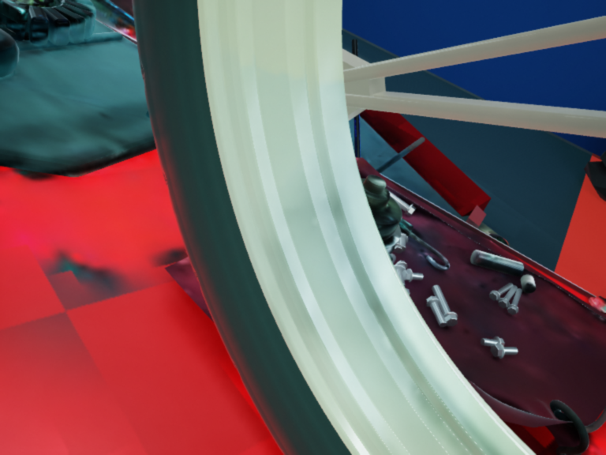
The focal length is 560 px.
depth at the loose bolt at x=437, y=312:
429 millimeters
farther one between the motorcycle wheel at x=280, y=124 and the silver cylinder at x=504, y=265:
The silver cylinder
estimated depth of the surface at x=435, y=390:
228 millimeters
